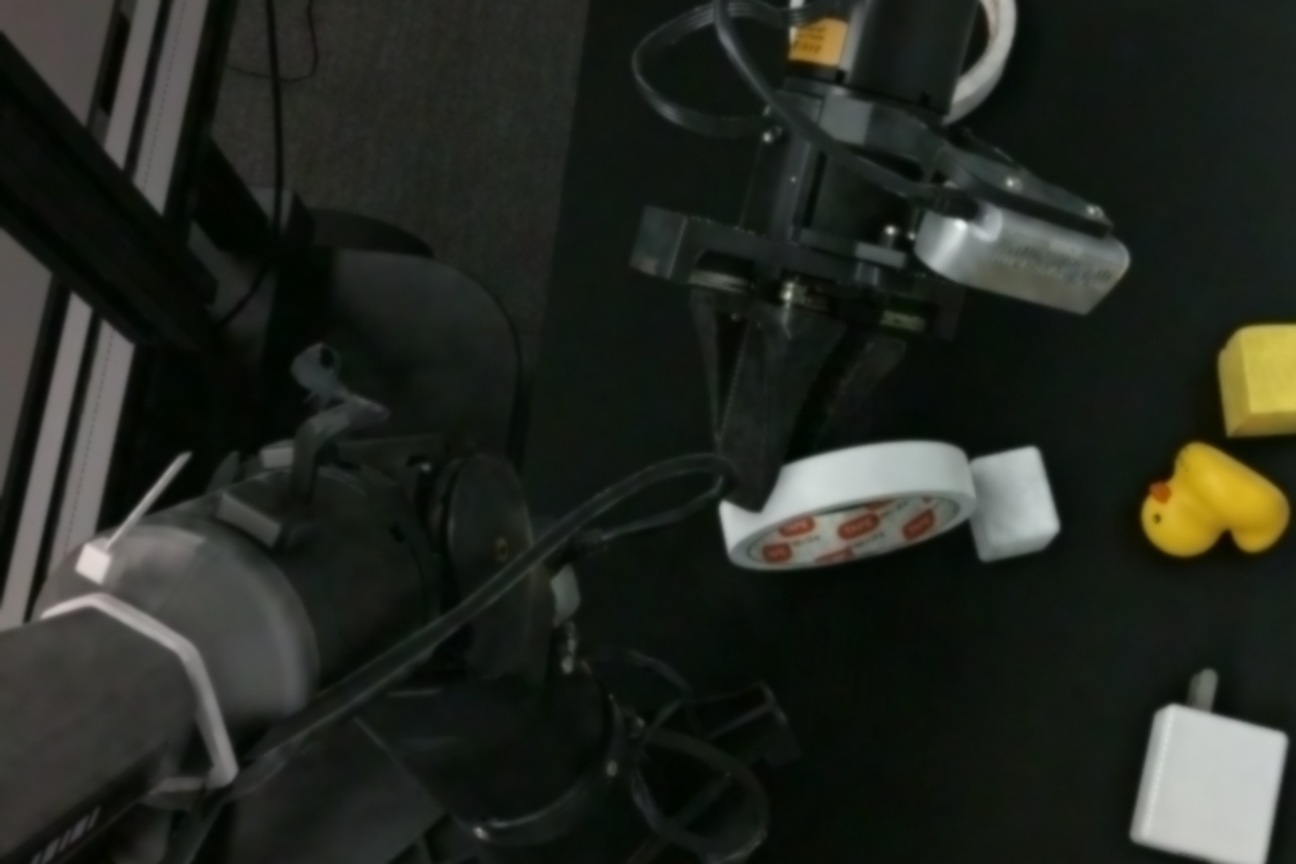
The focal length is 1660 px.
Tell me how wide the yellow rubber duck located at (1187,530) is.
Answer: Around 4.8 cm, I'd say.
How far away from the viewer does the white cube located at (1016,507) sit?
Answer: That's 62.1 cm.
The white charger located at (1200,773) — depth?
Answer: Looks like 61.1 cm.
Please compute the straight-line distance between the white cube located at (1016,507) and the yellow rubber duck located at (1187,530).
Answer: Roughly 6.7 cm in a straight line.
